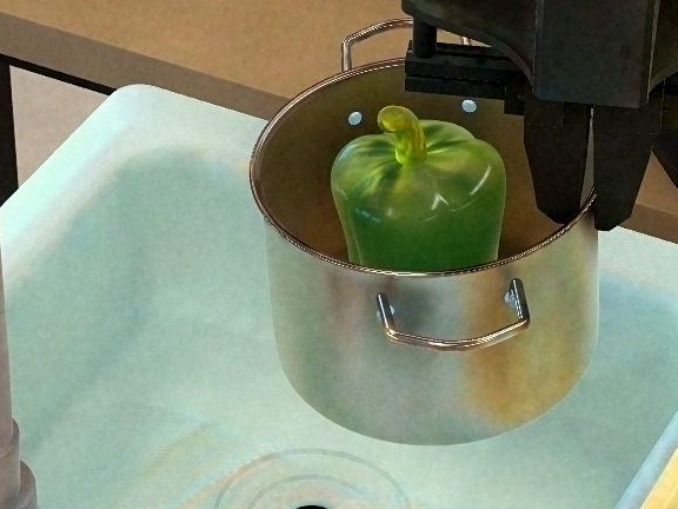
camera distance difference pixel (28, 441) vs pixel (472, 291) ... 16.4 cm.
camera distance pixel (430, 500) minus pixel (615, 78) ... 19.3 cm.
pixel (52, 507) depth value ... 93.7 cm.
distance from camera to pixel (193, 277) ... 100.7 cm.
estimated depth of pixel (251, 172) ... 82.1 cm.
